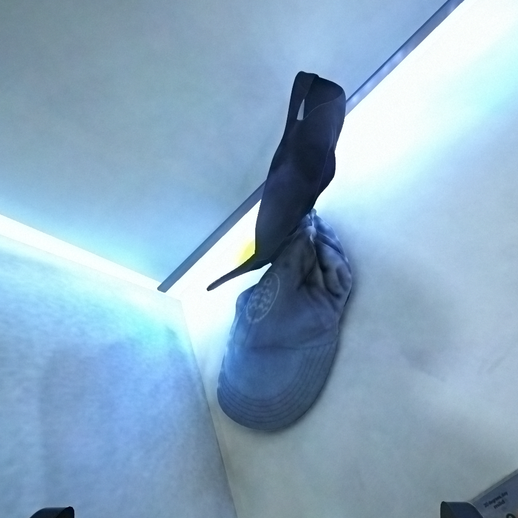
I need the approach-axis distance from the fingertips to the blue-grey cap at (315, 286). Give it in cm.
20.5cm
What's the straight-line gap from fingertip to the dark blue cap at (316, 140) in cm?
24.3cm
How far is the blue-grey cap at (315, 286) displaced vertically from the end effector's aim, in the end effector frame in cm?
up by 5.4cm
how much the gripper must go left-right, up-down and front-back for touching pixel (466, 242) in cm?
right by 17.6cm / up by 9.8cm / forward by 19.1cm
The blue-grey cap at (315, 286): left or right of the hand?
right
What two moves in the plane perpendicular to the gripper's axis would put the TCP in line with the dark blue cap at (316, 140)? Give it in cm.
right by 2.5cm / up by 18.4cm
